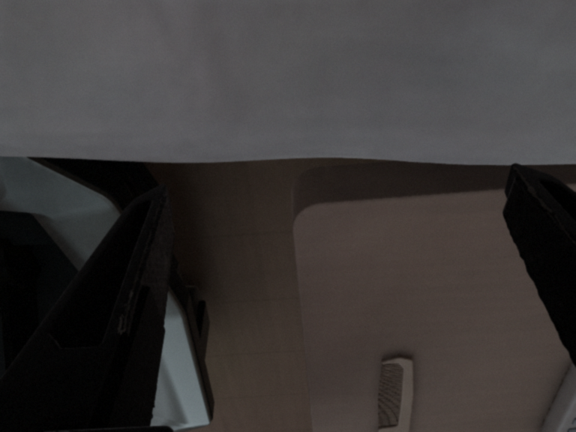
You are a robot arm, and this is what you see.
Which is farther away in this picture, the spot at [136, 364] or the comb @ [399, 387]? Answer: The comb @ [399, 387]
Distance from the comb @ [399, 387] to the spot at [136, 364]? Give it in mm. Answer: 343 millimeters
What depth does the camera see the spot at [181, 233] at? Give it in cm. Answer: 94.8 centimeters
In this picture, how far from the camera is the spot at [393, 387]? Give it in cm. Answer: 38.7 centimeters
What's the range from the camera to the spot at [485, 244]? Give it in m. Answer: 0.294 meters
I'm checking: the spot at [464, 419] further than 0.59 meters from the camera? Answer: No
